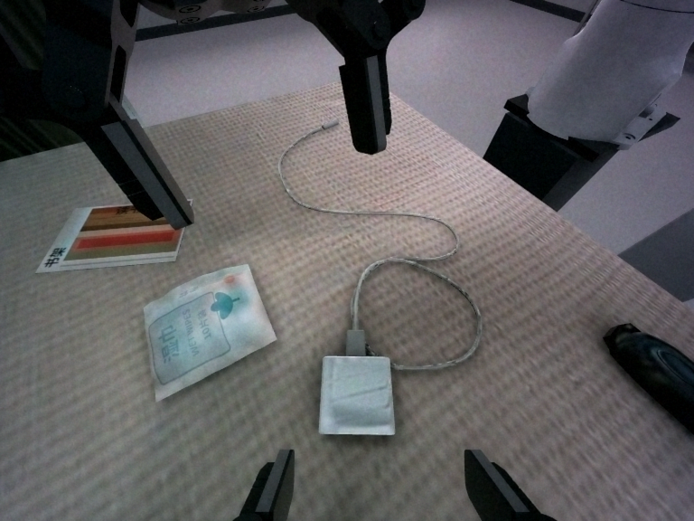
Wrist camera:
How far back from the lens is the white cable at [369, 269]? 25 centimeters.
How far does the black hair clipper at [647, 363] lie from the point of view of this shot? 20 centimeters.
Estimate depth: the striped card at [78, 248]. 28 centimeters.
How far does the camera sit from the white charger block at [342, 412]? 18 centimeters.
Find the distance between the cable plug at [356, 348] and the camera. 21 centimeters.
The black hair clipper at [647, 363] is how far from the cable plug at [356, 348]? 22 centimeters.
I'd like to know the distance between the point at [609, 272] and the white charger block at [342, 412]. 31 centimeters.
